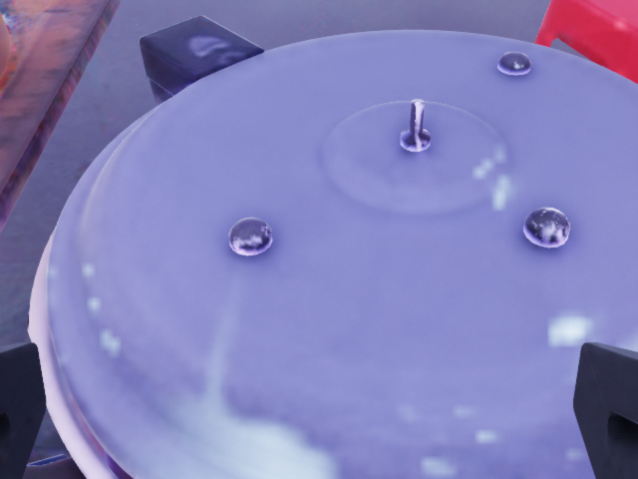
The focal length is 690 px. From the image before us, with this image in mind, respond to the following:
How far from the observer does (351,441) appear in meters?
0.227

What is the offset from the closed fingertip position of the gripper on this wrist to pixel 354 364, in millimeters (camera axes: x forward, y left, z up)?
(111, -14, -18)

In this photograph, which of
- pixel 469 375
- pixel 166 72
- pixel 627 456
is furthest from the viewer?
pixel 166 72

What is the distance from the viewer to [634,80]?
45.74 inches

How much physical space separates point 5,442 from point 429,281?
180mm

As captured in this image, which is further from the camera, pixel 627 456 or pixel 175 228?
pixel 175 228

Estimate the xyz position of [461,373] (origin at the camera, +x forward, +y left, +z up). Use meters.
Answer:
(0.236, -0.049, -0.046)

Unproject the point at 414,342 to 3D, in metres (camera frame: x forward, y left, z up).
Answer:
(0.246, -0.034, -0.037)

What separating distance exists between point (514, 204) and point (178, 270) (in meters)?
0.145

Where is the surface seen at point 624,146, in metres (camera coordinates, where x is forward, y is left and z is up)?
(0.326, -0.145, 0.044)

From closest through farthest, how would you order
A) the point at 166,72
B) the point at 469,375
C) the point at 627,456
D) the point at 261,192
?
the point at 627,456, the point at 469,375, the point at 261,192, the point at 166,72

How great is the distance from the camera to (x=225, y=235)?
29.0 centimetres

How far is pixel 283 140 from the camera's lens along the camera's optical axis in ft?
1.111

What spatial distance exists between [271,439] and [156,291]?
0.078m

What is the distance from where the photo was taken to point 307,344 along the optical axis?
0.808 feet

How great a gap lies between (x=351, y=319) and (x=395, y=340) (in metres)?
0.018

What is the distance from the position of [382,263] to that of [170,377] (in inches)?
3.61

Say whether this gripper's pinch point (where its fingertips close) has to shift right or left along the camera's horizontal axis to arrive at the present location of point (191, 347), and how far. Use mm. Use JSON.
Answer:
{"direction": "left", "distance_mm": 45}

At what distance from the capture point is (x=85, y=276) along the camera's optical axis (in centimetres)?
29.8

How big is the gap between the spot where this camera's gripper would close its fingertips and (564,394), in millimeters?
136

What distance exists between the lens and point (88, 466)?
0.820 feet

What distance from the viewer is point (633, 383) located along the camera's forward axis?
0.346 ft

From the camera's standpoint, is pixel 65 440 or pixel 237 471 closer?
pixel 237 471

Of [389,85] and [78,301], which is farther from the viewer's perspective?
[389,85]

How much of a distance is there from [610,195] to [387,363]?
0.136 m

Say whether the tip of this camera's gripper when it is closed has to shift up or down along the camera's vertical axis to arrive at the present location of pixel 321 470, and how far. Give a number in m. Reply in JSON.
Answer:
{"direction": "down", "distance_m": 0.051}

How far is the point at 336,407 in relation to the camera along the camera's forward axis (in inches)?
9.08
